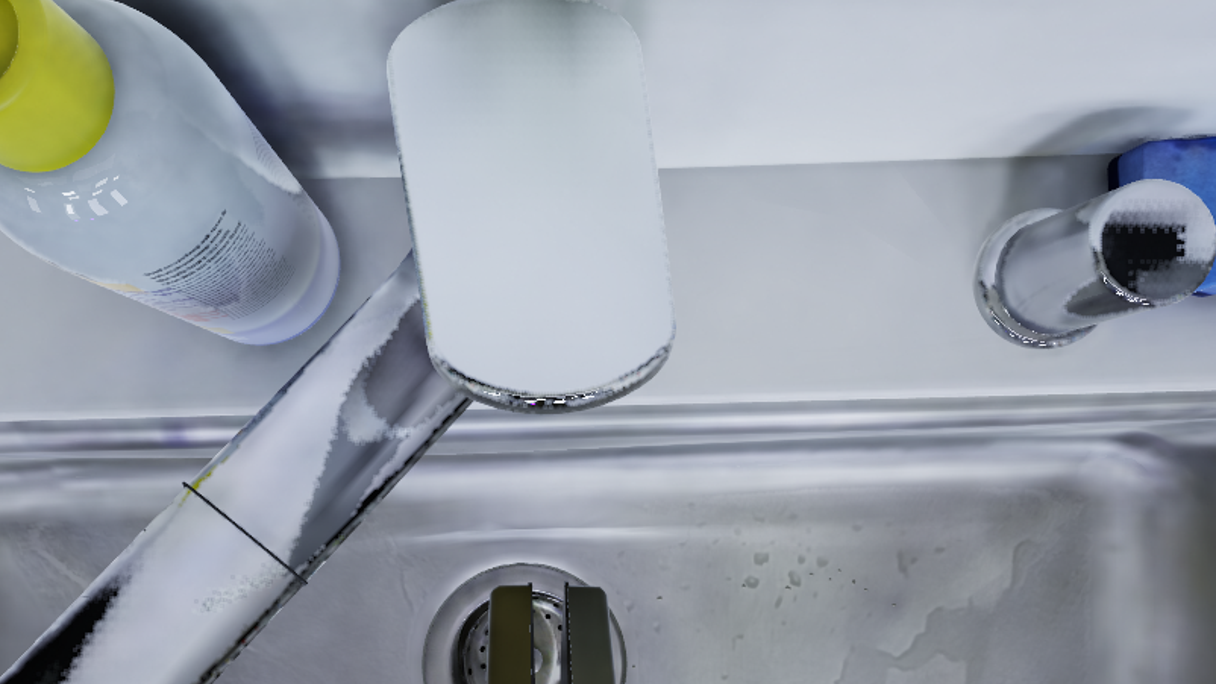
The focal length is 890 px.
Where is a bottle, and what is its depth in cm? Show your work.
Pixel: (170, 173)
Endpoints: (88, 280), (228, 92)
Size in the image = √((228 − 88)² + (280 − 92)²) = 234 px
Physical size ≈ 5.7 cm
Depth = focal length × physical size / size in the image = 890 × 5.7 / 234 = 21.7 cm
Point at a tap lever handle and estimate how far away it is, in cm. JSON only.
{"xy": [534, 307], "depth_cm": 13.6}
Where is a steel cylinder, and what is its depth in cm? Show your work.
Pixel: (1154, 263)
Endpoints: (1072, 206), (1117, 318)
Size in the image = √((1117 − 1072)² + (318 − 206)²) = 121 px
Physical size ≈ 4.2 cm
Depth = focal length × physical size / size in the image = 890 × 4.2 / 121 = 30.9 cm
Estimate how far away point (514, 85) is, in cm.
17.6
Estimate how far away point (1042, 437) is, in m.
0.468
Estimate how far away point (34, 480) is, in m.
0.485
